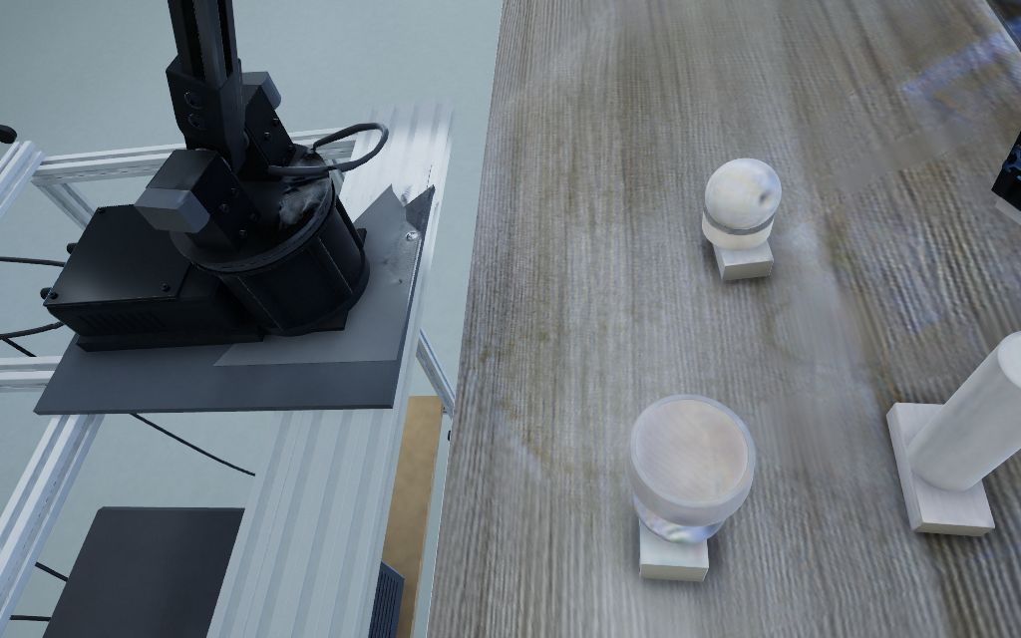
[request] Can you estimate how wide the goblet actually is? No need to be exact. Answer in a sentence.
[reply] I'd put it at 5 cm.
[request] Edge to edge, how wide is the wooden ball? No need to be exact. Tell me briefly.
[reply] The wooden ball: about 4 cm.
[request] Which would the camera see as farther away: the flat wooden block at (969,510) or the wooden cylinder? Answer in a sentence.
[reply] I'd go with the flat wooden block.
[request] Can you tell me which is farther away, the wooden ball or the goblet? Answer in a sentence.
[reply] The wooden ball, it's more distant.
